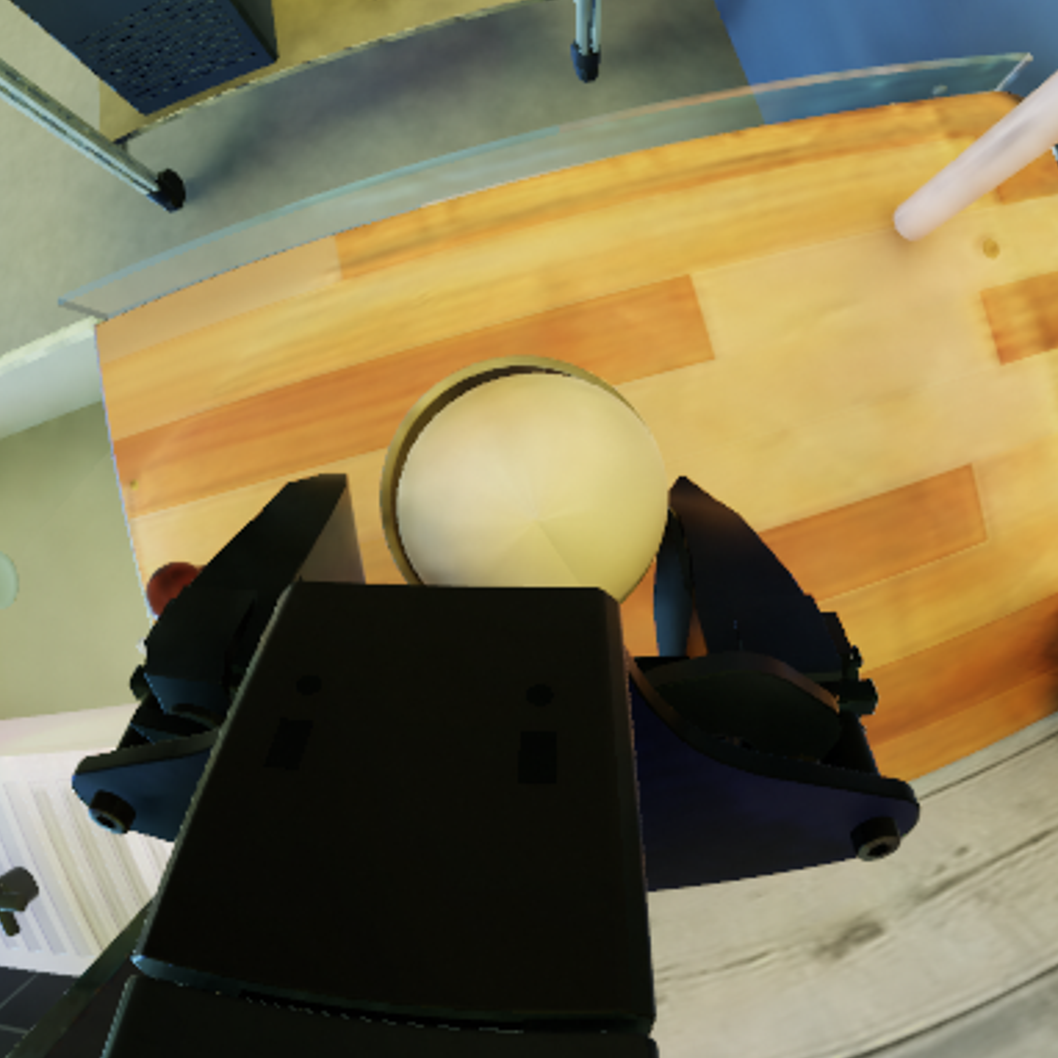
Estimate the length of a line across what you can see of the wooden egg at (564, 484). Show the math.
Actual span ~ 3.7 cm
Edge pixels: (402, 473), (667, 491)
Apparent span = sqrt((667 - 402)**2 + (491 - 473)**2) = 266 px
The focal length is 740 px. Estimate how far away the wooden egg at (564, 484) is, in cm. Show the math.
Depth = focal length * actual span / apparent span = 740 * 3.7 / 266 = 10.3 cm
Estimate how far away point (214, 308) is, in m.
0.250
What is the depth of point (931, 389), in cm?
24.3
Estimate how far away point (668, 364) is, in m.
0.245
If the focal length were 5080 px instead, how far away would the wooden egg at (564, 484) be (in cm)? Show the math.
Depth = focal length * actual span / apparent span = 5080 * 3.7 / 266 = 70.7 cm
